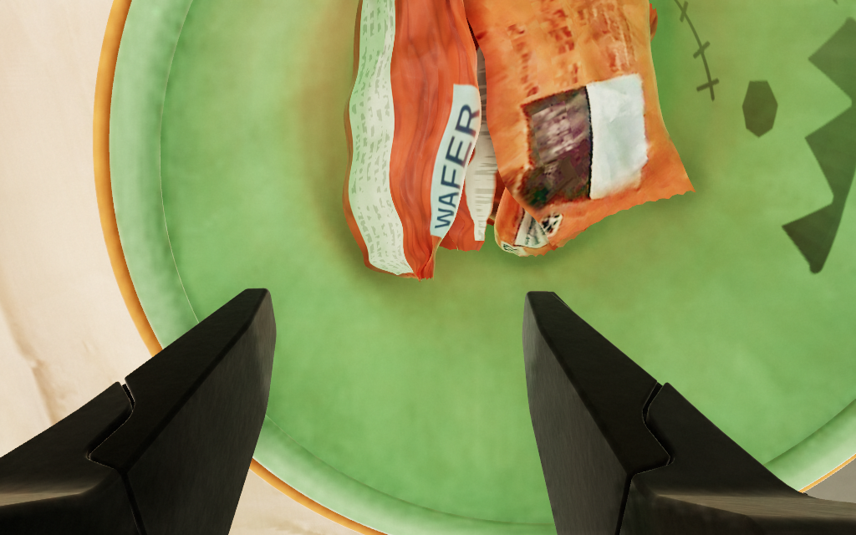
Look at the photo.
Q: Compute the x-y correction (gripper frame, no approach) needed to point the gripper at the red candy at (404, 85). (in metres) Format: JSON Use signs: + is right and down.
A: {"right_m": 0.000, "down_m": -0.021}
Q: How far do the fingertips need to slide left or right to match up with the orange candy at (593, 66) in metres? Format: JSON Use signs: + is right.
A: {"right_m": 0.049}
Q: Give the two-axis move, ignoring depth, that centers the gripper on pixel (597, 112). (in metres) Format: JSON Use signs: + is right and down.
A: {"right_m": 0.050, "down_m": -0.013}
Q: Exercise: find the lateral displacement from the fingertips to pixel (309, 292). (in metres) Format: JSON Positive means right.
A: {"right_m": -0.024}
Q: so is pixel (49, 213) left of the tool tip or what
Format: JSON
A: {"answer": true}
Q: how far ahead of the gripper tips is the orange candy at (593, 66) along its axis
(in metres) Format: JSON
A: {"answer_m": 0.075}
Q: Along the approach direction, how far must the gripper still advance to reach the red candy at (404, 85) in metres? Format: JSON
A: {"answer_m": 0.067}
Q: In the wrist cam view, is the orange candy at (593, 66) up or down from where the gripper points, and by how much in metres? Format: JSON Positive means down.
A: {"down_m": -0.024}
